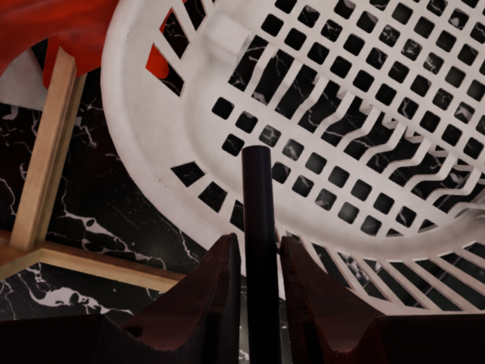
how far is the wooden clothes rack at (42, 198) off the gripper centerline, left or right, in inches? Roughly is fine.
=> left: 6
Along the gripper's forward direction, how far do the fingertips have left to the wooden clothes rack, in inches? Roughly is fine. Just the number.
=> 5
